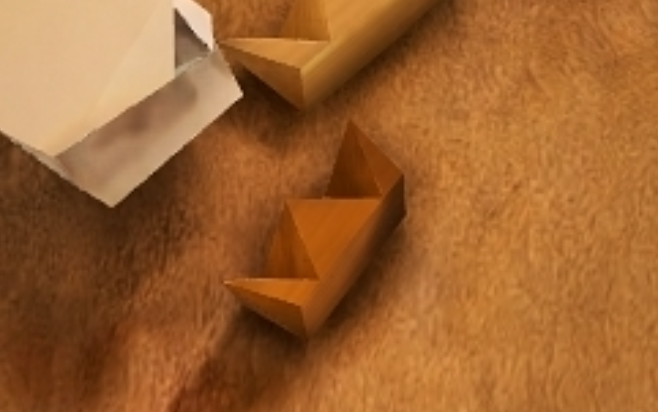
Measured from the camera, the white paper package at pixel column 110, row 80 is one hundred one centimetres away.
Pixel column 574, row 369 sits one hundred five centimetres from the camera.
The Euclidean distance from the white paper package at pixel column 110, row 80 to pixel column 574, row 369 measures fourteen centimetres.
Looking through the camera, pixel column 446, row 236 is about one hundred seven centimetres away.
